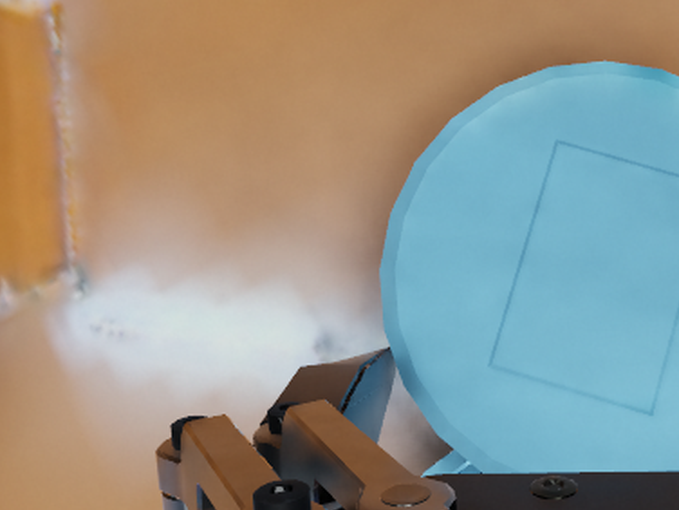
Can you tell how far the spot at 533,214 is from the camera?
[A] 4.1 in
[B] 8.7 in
[B] 8.7 in

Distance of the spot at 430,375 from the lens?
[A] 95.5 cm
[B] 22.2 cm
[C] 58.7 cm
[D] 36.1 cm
[B] 22.2 cm

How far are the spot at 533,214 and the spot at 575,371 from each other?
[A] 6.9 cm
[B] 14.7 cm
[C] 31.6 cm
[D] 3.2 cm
[D] 3.2 cm

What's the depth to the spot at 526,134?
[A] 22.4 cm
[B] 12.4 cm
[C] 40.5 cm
[A] 22.4 cm

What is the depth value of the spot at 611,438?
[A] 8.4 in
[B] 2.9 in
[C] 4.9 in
[A] 8.4 in

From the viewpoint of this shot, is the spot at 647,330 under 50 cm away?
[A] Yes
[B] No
[A] Yes

